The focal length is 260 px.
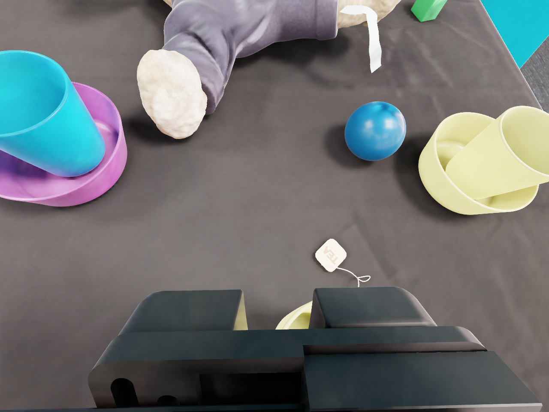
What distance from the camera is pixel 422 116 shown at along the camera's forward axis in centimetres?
34.4

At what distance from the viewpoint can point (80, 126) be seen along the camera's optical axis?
8.20 inches

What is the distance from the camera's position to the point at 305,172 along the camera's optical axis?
0.29 m

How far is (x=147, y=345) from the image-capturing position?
39mm

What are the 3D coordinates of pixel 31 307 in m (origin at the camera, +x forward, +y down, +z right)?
(0.215, 0.084, -0.202)

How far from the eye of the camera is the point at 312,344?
0.04 metres

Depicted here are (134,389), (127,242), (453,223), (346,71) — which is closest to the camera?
(134,389)

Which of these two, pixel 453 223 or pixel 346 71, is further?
pixel 346 71

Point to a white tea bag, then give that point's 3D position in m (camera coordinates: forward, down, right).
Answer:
[332,249], at (0.262, 0.045, 0.058)

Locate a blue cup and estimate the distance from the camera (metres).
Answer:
[49,112], 0.240 metres

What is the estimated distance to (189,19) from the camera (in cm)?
24.9

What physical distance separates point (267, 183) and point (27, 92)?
0.22 metres

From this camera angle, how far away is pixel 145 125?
0.28 m

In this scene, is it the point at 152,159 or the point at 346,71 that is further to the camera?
the point at 346,71

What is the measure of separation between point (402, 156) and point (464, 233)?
111 millimetres

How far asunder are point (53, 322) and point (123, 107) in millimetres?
221

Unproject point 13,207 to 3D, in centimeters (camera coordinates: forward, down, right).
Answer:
(23.9, 0.1, -24.1)

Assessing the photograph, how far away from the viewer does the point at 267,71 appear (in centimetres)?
33.4

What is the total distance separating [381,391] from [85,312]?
0.26m

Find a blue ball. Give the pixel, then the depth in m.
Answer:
[382,136], 0.256 m
